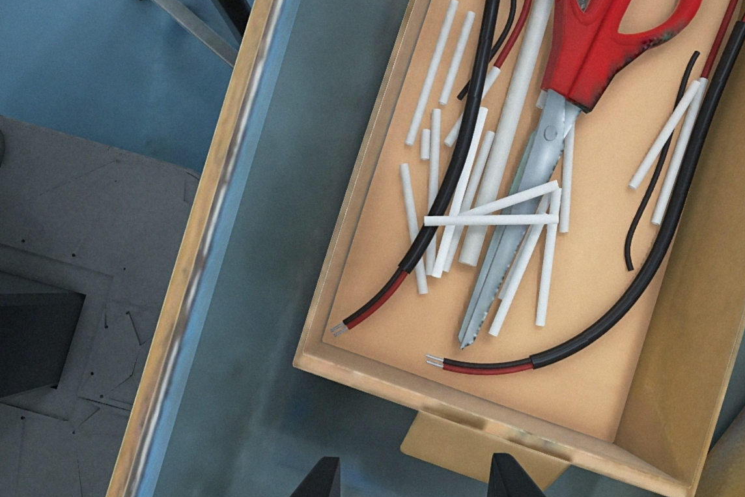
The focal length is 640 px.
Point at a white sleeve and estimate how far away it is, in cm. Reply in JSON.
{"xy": [660, 144], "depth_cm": 25.0}
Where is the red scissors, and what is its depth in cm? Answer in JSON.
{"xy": [578, 53], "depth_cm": 24.1}
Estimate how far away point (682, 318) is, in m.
0.230
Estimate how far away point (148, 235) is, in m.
0.805
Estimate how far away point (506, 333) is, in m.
0.250
